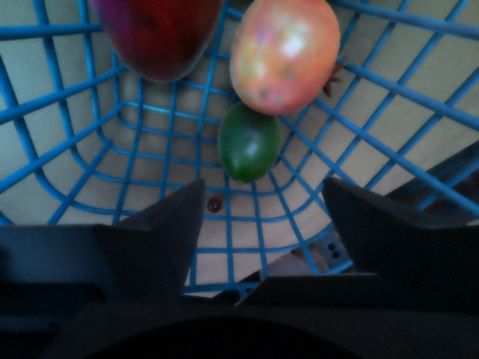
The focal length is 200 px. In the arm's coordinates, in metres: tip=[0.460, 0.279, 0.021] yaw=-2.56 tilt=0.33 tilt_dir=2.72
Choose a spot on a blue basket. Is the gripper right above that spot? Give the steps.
Blue basket: at (440, 25)
Going straight down, the gripper lands at: (241, 126)
Offset right in the picture: about 0.094 m
Offset up in the picture: about 0.065 m
Picture right, in the arm's axes = (cos(yaw), sin(yaw)) = (cos(-2.56), sin(-2.56)) = (-0.836, -0.549)
Picture up, in the arm's axes = (-sin(yaw), cos(yaw)) = (0.549, -0.836)
Move = offset right * picture right + offset up * picture up = 0.094 * (-0.836, -0.549) + 0.065 * (0.549, -0.836) = (-0.043, -0.106) m
New position = tip + move = (0.460, 0.279) + (-0.043, -0.106) = (0.417, 0.173) m
Length of the move = sqrt((-0.043)^2 + (-0.106)^2) = 0.114 m
Lined up (within 0.02 m)? 0.114 >= 0.02, so no
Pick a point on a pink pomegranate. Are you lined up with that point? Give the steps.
Pink pomegranate: at (287, 66)
Going straight down, the gripper lands at: (241, 126)
Offset right in the picture: about 0.024 m
Offset up in the picture: about 0.047 m
Picture right, in the arm's axes = (cos(yaw), sin(yaw)) = (cos(-2.56), sin(-2.56)) = (-0.836, -0.549)
Picture up, in the arm's axes = (-sin(yaw), cos(yaw)) = (0.549, -0.836)
Move = offset right * picture right + offset up * picture up = 0.024 * (-0.836, -0.549) + 0.047 * (0.549, -0.836) = (0.006, -0.052) m
New position = tip + move = (0.460, 0.279) + (0.006, -0.052) = (0.466, 0.227) m
Length of the move = sqrt(0.006^2 + (-0.052)^2) = 0.052 m
Lined up (within 0.02 m)? 0.052 >= 0.02, so no
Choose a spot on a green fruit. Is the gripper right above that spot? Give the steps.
Green fruit: at (245, 161)
Going straight down, the gripper lands at: (241, 126)
Offset right in the picture: about -0.001 m
Offset up in the picture: about -0.021 m
Picture right, in the arm's axes = (cos(yaw), sin(yaw)) = (cos(-2.56), sin(-2.56)) = (-0.836, -0.549)
Picture up, in the arm's axes = (-sin(yaw), cos(yaw)) = (0.549, -0.836)
Move = offset right * picture right + offset up * picture up = -0.001 * (-0.836, -0.549) + (-0.021) * (0.549, -0.836) = (-0.011, 0.018) m
New position = tip + move = (0.460, 0.279) + (-0.011, 0.018) = (0.449, 0.297) m
Length of the move = sqrt((-0.011)^2 + 0.018^2) = 0.021 m
Lined up (within 0.02 m)? 0.021 >= 0.02, so no
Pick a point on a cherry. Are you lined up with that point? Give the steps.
Cherry: at (216, 206)
Going straight down, the gripper lands at: (241, 126)
Offset right in the picture: about -0.030 m
Offset up in the picture: about -0.133 m
Picture right, in the arm's axes = (cos(yaw), sin(yaw)) = (cos(-2.56), sin(-2.56)) = (-0.836, -0.549)
Picture up, in the arm's axes = (-sin(yaw), cos(yaw)) = (0.549, -0.836)
Move = offset right * picture right + offset up * picture up = -0.030 * (-0.836, -0.549) + (-0.133) * (0.549, -0.836) = (-0.048, 0.128) m
New position = tip + move = (0.460, 0.279) + (-0.048, 0.128) = (0.412, 0.407) m
Length of the move = sqrt((-0.048)^2 + 0.128^2) = 0.137 m
Lined up (within 0.02 m)? 0.137 >= 0.02, so no
